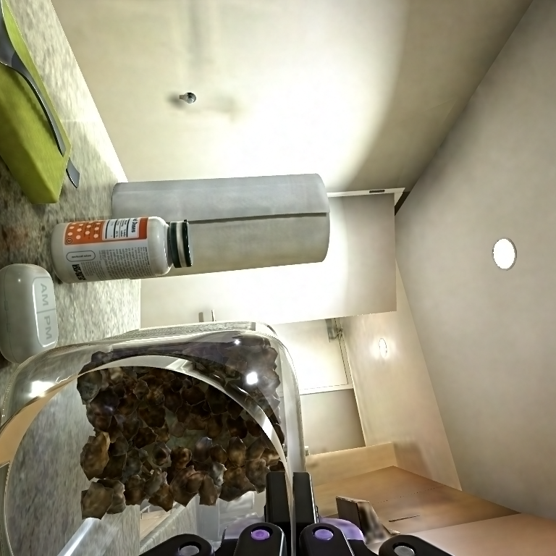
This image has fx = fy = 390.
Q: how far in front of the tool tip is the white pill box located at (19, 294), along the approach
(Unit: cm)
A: around 7.4 centimetres
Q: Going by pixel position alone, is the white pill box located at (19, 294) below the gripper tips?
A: no
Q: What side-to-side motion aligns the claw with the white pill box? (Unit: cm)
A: 15.0 centimetres left
